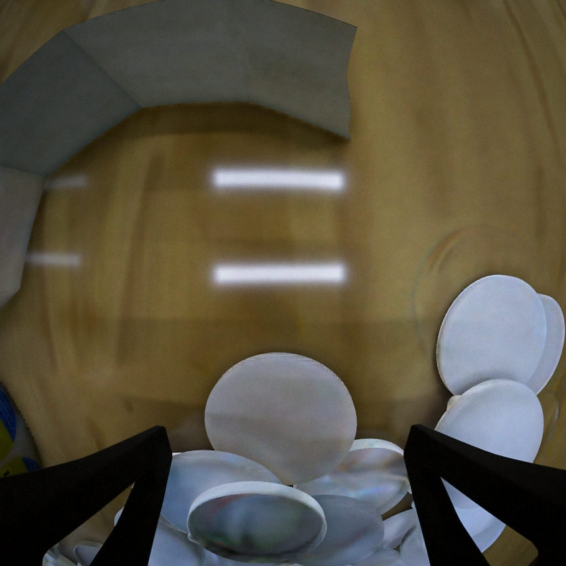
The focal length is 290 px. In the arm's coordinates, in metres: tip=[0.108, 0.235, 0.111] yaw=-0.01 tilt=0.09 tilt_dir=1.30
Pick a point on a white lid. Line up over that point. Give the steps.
White lid: at (310, 408)
Going straight down, the gripper lands at: (287, 425)
Error right in the image ≈ 0.008 m
Error up in the image ≈ 0.007 m
Image right, in the arm's axes = (cos(yaw), sin(yaw)) = (cos(-0.01), sin(-0.01)) = (1.000, -0.010)
Image up, in the arm's axes = (-sin(yaw), cos(yaw)) = (0.010, 1.000)
Move = error right · image right + error up · image up = 0.008 · (1.000, -0.010) + 0.007 · (0.010, 1.000) = (0.008, 0.007) m
Goal = tip + move = (0.108, 0.235) + (0.008, 0.007) = (0.116, 0.242) m
Distance to move = √(0.008² + 0.007²) = 0.011 m
Lined up already (within 0.02 m)? 0.011 < 0.02, so yes
